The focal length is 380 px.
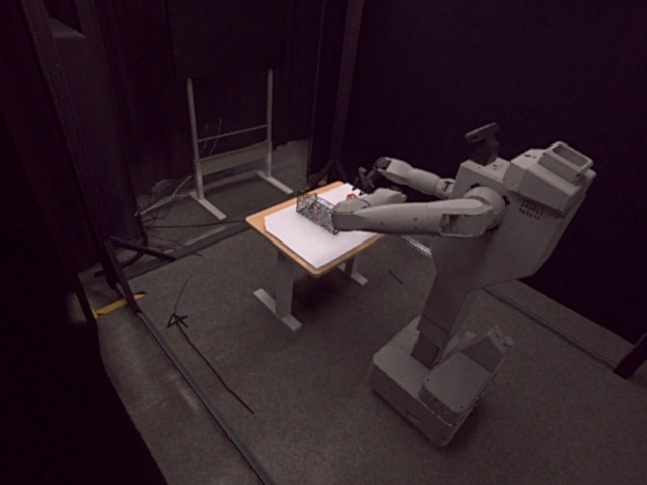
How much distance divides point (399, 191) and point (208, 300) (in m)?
1.473

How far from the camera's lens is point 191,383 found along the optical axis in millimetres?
1992

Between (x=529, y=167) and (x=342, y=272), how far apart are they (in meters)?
1.792

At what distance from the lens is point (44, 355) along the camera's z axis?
2.074 metres

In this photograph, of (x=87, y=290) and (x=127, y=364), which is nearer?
(x=127, y=364)

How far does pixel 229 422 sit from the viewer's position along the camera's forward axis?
185.5cm

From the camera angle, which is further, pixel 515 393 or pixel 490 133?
pixel 515 393

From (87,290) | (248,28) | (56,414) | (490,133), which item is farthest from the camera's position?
(248,28)

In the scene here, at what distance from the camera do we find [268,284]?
268.4cm

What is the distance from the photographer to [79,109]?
7.156 ft

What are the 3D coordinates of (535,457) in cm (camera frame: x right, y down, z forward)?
(106.3, 107.8, 191.9)

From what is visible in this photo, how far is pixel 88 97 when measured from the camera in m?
2.183

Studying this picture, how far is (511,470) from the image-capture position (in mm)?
1856

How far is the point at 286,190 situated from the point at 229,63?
1.211 m

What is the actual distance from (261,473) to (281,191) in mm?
2526

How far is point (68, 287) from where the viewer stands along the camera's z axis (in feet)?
8.095

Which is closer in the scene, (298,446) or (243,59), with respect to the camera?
(298,446)

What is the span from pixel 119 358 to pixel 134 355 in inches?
3.00

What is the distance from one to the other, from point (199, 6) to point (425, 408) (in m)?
2.771

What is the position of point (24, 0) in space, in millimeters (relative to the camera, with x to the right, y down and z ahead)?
(-1189, -964, 1522)

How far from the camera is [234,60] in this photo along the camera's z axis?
2.885m

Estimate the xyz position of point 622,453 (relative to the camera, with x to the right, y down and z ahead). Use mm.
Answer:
(1550, 1094, 1984)

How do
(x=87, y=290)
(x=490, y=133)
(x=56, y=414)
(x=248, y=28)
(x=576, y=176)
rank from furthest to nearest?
(x=248, y=28) → (x=87, y=290) → (x=56, y=414) → (x=490, y=133) → (x=576, y=176)
